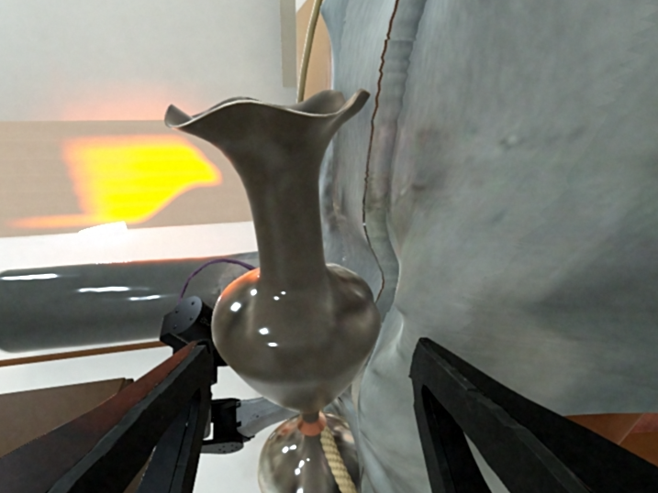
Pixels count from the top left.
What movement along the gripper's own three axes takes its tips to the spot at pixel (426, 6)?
3.8cm to the right, 9.4cm up, 5.9cm forward
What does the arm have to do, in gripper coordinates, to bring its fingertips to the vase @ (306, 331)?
0.2cm to the left, 1.8cm down, 3.1cm forward
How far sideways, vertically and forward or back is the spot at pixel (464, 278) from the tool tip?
4.4cm to the right, 2.4cm up, 0.5cm forward
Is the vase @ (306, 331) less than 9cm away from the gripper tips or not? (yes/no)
Yes
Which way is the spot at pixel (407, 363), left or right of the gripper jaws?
Right
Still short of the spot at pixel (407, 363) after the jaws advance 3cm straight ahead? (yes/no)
No
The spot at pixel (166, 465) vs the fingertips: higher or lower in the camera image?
Lower
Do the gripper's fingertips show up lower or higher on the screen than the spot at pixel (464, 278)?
Lower
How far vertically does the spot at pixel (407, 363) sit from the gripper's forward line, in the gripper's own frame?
1.8cm down
